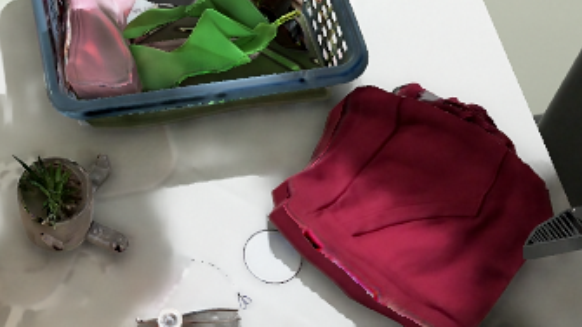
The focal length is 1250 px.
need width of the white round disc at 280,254 approx. 5.1 cm
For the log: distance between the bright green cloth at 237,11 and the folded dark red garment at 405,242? approx. 26.2 cm
